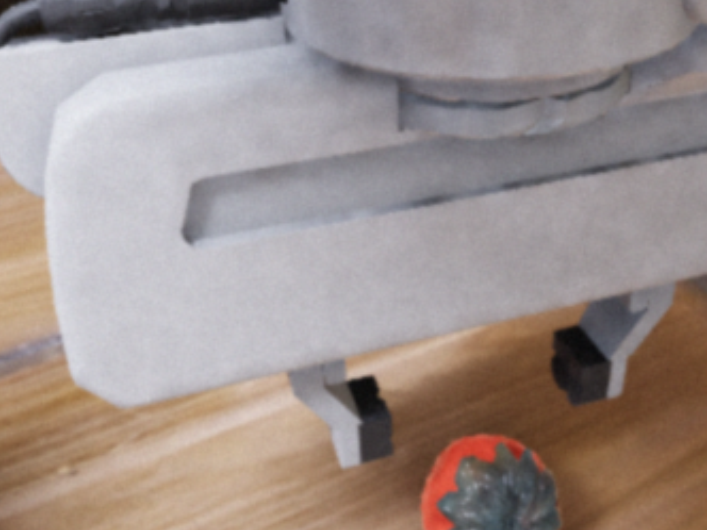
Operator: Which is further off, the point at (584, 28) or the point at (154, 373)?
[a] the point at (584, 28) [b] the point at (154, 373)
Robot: [b] the point at (154, 373)
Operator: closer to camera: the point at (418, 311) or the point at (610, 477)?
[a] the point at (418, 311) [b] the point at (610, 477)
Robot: [a] the point at (418, 311)
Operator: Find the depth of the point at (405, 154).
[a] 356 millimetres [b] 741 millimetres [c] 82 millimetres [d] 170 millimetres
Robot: [d] 170 millimetres
